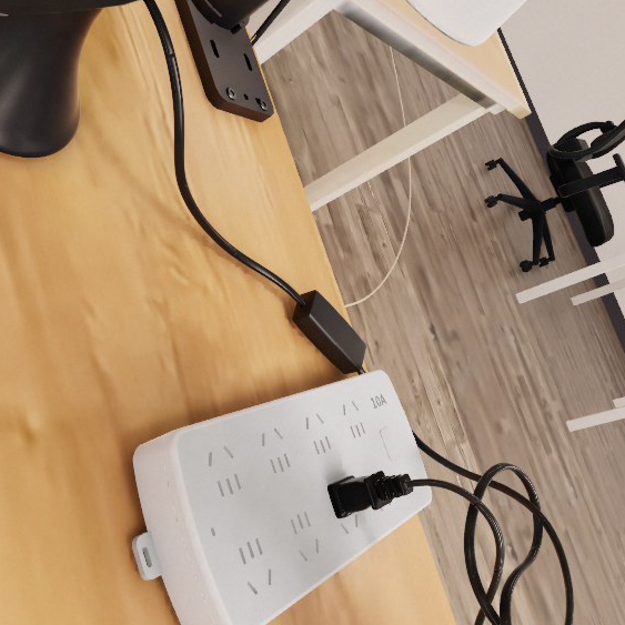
viewer distance to the inline cable switch near <333, 348>	476 millimetres
Euclidean the inline cable switch near <333, 348>–the point at <179, 425>	153 millimetres
the white power strip near <244, 476> depth estimate	329 millimetres
the white power strip near <244, 476> to the point at <259, 76> dist	334 millimetres
camera range to the point at <259, 76>	540 millimetres
the black power plug near <358, 499> distance from lens	372 millimetres
depth at the point at <179, 425>	350 millimetres
